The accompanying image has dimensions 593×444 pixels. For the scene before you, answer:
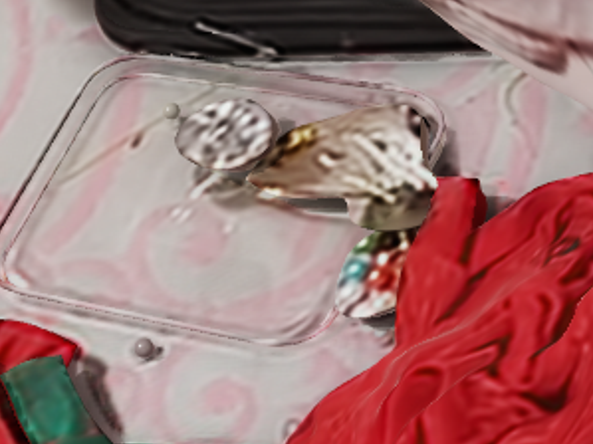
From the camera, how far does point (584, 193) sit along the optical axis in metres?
0.66

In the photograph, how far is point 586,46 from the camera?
65.3 centimetres

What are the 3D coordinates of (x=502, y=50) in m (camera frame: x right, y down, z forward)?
(0.051, -0.043, 0.680)

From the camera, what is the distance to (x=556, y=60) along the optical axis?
2.194ft

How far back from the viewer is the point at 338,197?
2.242ft

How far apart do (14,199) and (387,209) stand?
3.83 inches

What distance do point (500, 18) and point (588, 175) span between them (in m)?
0.04

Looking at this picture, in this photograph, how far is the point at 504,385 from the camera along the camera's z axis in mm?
584

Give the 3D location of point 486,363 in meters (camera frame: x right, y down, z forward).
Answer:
(0.041, 0.031, 0.593)

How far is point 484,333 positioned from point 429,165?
0.290 ft

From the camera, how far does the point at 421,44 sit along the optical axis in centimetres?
72.4

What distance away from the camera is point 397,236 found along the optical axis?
0.67m

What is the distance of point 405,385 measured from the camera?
1.940ft

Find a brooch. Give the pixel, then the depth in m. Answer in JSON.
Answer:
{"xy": [248, 139], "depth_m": 0.696}
